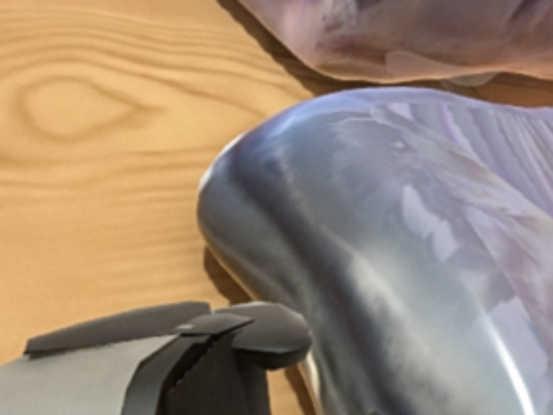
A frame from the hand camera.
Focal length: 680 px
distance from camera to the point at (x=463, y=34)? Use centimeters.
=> roughly 31.6 cm
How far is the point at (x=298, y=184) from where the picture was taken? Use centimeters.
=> roughly 16.2 cm
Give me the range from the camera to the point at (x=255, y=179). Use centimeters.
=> roughly 17.3 cm
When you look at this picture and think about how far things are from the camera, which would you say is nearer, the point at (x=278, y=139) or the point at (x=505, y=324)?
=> the point at (x=505, y=324)
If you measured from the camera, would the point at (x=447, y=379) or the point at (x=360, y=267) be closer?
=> the point at (x=447, y=379)
